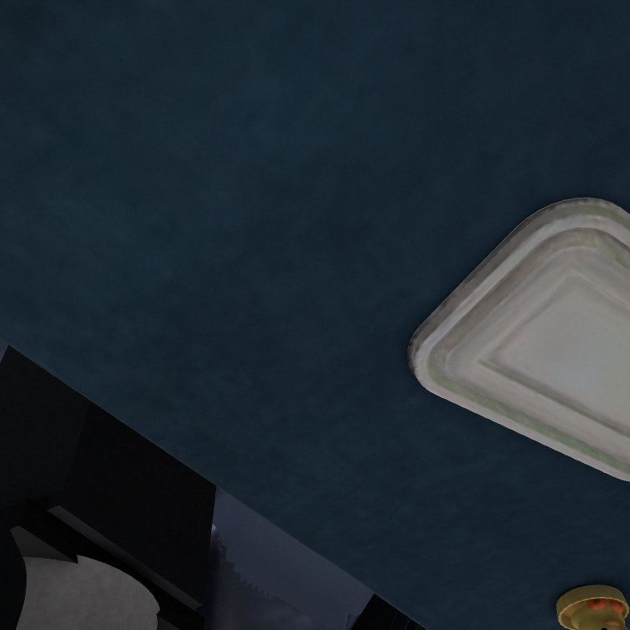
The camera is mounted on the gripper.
Which sits in front relative to the camera, point (108,276) or point (177,499)?
point (108,276)
please estimate depth for point (378,166)
Answer in mm.
293
point (588,27) vs point (323,327), which is further away
point (323,327)
Does the gap between the lens and point (588,34) exceed 160 mm?
yes
What's the distance from my viewpoint to point (59,11), in mm?
253
